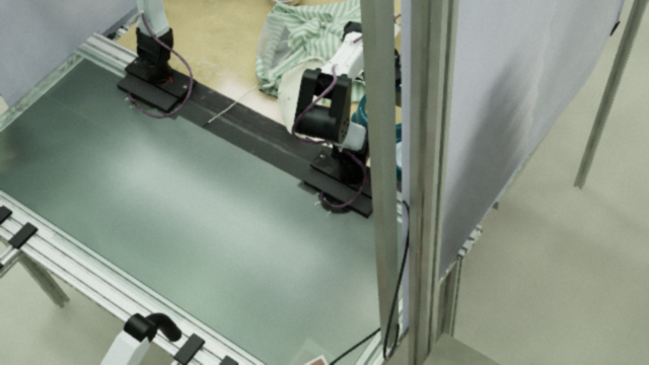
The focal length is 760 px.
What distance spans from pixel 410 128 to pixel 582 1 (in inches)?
30.53

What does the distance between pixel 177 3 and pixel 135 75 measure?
1.034ft

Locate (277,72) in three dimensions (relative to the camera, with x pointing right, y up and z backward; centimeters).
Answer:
(-12.3, 28.6, -197.5)

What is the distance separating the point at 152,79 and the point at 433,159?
44.97 inches

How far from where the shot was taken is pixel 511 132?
1.570 m

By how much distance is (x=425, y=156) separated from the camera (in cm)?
105.6

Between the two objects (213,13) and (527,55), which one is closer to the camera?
(527,55)

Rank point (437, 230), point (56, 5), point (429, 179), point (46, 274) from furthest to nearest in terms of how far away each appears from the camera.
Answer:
point (46, 274) → point (56, 5) → point (437, 230) → point (429, 179)

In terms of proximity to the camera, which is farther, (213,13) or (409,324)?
(213,13)

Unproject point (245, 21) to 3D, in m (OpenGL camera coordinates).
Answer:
(-0.221, 0.452, -2.133)

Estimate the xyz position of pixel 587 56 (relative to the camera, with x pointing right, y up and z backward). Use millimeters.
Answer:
(638, 306, -1839)

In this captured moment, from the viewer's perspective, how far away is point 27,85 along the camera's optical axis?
2037 millimetres

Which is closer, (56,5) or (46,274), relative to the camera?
(56,5)

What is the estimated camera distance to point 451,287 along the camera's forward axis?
1850mm

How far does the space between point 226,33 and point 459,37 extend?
118.3 centimetres

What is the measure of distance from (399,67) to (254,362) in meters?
0.717

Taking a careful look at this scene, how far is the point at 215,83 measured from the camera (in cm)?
200.7

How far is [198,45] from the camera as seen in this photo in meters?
2.096

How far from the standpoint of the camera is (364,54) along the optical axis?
862mm

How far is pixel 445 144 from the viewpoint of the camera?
1.037m

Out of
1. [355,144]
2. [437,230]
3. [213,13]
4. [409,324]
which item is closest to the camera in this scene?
[437,230]

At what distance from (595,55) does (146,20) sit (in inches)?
44.09

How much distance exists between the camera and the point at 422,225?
1.206 metres
